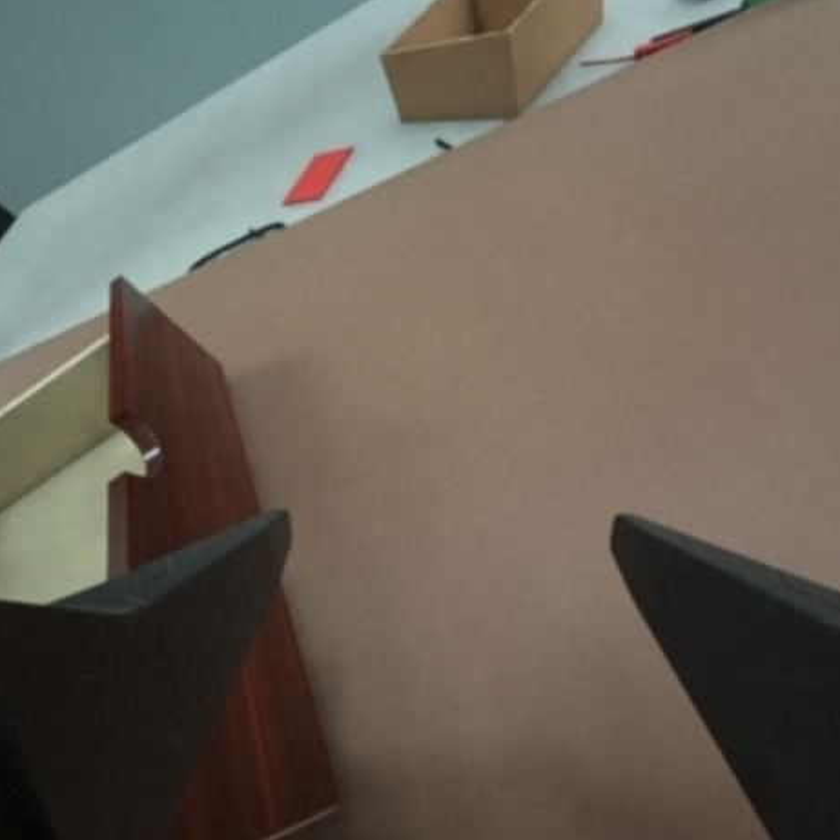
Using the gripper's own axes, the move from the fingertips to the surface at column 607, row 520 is 8.3 centimeters right, 4.0 centimeters down and 8.2 centimeters forward.
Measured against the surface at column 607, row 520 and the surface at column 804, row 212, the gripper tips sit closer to the surface at column 607, row 520.
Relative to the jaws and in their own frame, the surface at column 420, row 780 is 0.6 centimeters left, 13.5 centimeters down and 2.3 centimeters forward.
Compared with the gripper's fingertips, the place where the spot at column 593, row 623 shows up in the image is lower.
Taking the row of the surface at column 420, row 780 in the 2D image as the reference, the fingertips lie above it.
